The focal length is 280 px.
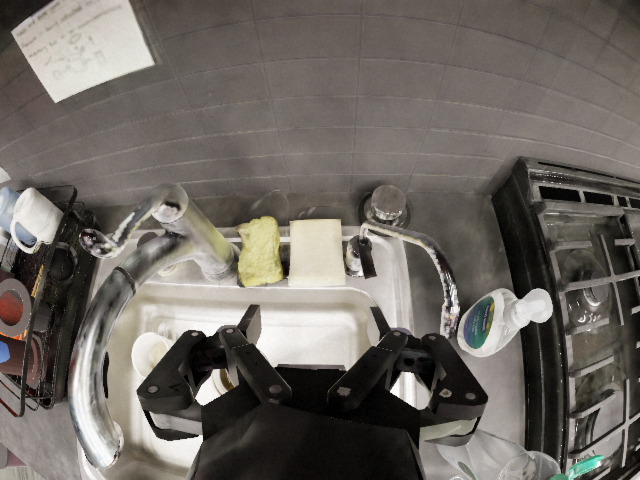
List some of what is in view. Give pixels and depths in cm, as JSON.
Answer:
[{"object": "yellow sponge", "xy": [253, 257], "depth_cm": 39.3}, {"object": "white cup", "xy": [36, 220], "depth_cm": 33.2}, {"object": "black dish rack", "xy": [28, 340], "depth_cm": 23.7}, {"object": "large chrome faucet", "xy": [89, 412], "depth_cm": 14.8}, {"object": "cream block", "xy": [324, 266], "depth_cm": 37.3}, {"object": "small thin faucet", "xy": [425, 240], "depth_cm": 17.5}]

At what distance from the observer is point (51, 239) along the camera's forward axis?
1.246ft

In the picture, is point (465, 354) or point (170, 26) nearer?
point (170, 26)

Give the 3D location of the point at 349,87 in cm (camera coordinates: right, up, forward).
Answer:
(3.2, 16.5, 27.7)

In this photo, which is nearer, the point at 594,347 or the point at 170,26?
the point at 170,26

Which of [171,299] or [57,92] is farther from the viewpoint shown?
[171,299]

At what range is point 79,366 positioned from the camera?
0.156m

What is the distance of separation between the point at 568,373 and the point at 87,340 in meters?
0.520

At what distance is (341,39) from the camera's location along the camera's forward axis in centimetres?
22.3

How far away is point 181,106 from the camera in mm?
287

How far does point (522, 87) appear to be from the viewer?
0.799ft

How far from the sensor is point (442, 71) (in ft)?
0.810

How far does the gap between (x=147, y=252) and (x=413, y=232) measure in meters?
0.236

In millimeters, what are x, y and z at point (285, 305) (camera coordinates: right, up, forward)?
(-60, -114, 485)

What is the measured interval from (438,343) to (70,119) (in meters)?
0.487

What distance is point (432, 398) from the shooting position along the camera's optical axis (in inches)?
3.63

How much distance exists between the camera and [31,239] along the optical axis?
0.371m

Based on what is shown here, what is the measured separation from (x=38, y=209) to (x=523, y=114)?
2.582 feet
